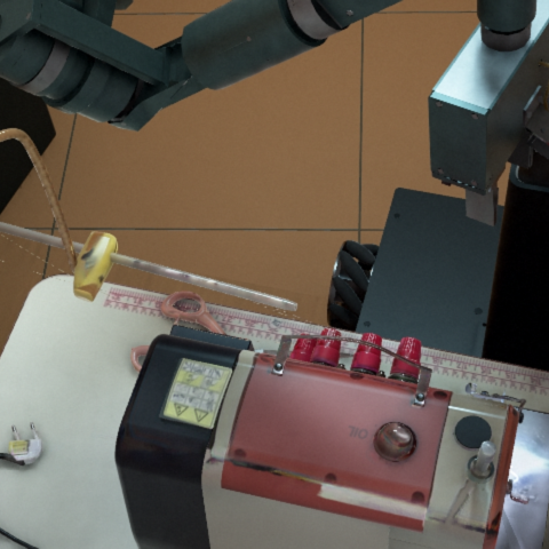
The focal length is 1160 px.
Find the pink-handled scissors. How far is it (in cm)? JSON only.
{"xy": [211, 321], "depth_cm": 122.4}
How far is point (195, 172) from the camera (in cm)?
233.8
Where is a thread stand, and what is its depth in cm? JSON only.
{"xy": [87, 267], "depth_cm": 73.9}
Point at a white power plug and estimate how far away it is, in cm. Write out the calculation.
Location: (34, 445)
Opposite edges: (9, 446), (42, 440)
Apparent size = sqrt((42 - 9)**2 + (446 - 440)**2) = 34 px
Actual size ~ 3.3 cm
Depth = focal length * actual size / apparent size = 1160 * 3.3 / 34 = 112.6 cm
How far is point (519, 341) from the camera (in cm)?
152.3
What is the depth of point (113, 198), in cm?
230.8
